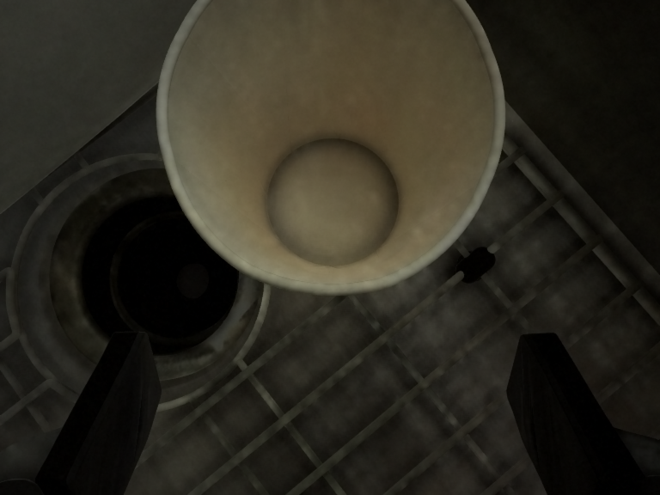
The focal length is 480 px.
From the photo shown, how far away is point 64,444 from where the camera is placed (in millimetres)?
83

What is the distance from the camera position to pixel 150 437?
246mm

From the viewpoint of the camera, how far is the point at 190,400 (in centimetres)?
22.0

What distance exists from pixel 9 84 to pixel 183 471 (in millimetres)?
189

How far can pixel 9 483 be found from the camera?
74mm

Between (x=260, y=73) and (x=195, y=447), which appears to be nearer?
(x=260, y=73)

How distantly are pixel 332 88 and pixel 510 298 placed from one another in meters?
0.141

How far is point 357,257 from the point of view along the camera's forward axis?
0.217 metres

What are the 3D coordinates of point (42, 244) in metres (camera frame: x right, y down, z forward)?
(-0.154, -0.002, 0.259)

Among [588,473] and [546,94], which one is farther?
[546,94]

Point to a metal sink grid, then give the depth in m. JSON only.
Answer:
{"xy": [475, 270], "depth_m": 0.221}

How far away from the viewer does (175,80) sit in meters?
0.122

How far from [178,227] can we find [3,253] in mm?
97

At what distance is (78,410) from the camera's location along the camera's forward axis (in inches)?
3.51

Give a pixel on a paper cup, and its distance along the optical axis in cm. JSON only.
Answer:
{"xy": [388, 154], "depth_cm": 21.3}

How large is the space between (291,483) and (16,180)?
18.6 centimetres

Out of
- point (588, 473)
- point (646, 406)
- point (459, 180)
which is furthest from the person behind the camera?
point (646, 406)

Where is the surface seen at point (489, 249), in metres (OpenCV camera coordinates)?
(0.074, 0.001, 0.224)

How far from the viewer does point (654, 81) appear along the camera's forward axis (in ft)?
0.547
